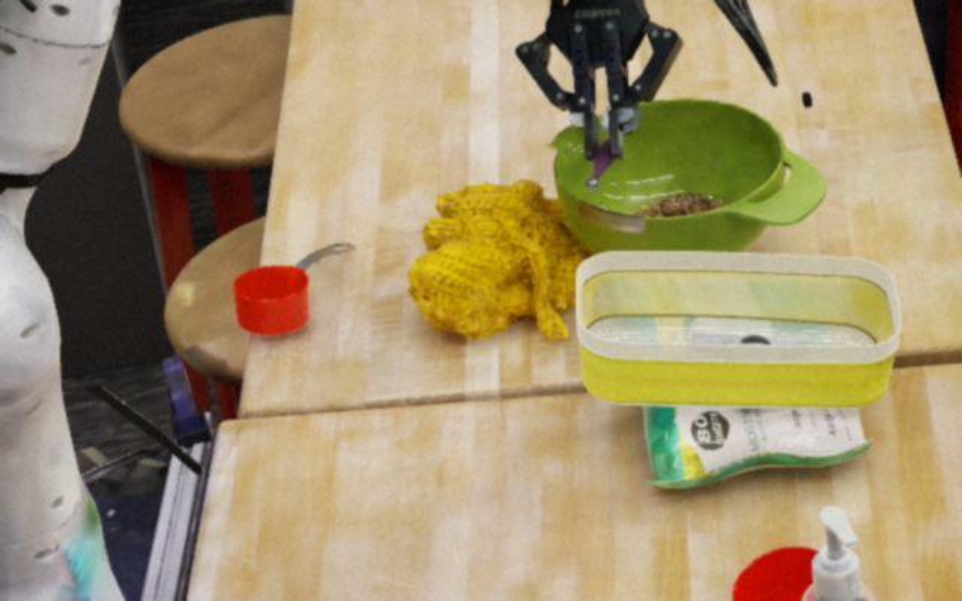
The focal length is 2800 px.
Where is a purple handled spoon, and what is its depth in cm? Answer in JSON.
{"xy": [591, 184], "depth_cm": 213.8}
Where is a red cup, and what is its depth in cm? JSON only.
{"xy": [263, 305], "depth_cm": 225.8}
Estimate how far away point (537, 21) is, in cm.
267.7
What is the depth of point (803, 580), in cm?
192.0
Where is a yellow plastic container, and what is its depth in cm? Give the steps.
Location: (851, 334)
Opposite edges: (577, 329), (901, 329)
Size in the image = 901 - 577 = 324 px
Real size ≈ 24.0 cm
Distance = focal length · real size / size in the image = 2800 · 24.0 / 324 = 207.4 cm
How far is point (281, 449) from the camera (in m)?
2.151
